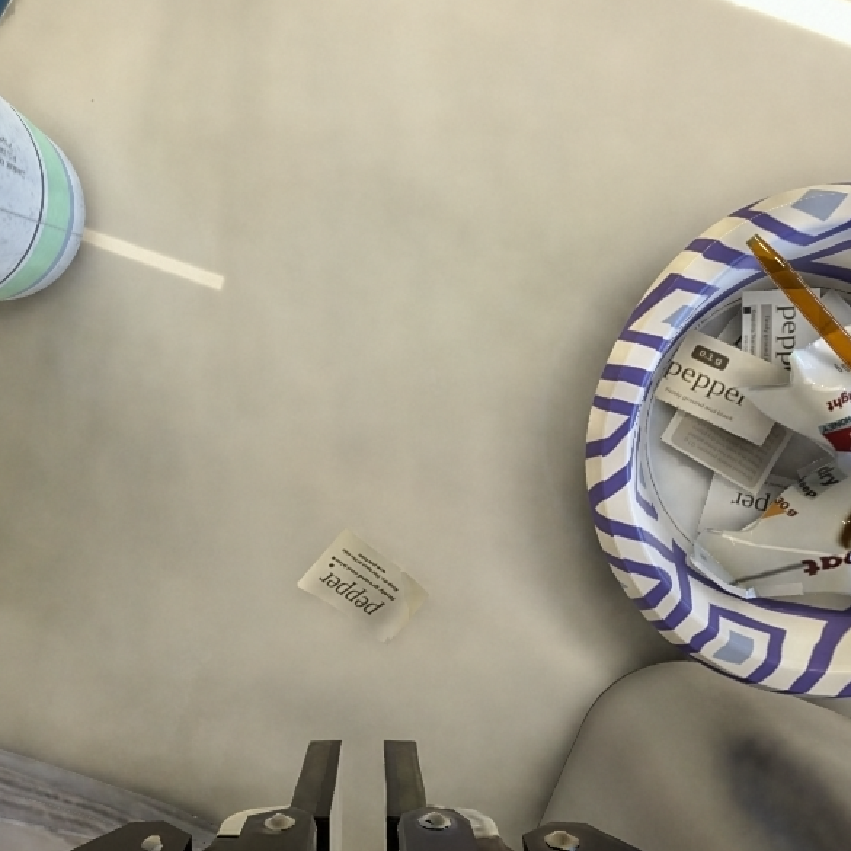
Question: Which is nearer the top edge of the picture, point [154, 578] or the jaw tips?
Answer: point [154, 578]

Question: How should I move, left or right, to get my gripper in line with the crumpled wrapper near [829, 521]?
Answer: right

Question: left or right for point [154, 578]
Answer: left

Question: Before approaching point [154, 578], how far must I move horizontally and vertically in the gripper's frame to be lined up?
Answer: left 2.9 inches and up 1.4 inches

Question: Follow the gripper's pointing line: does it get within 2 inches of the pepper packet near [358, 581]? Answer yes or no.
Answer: yes

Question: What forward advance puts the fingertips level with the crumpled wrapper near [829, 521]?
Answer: around 2.2 inches

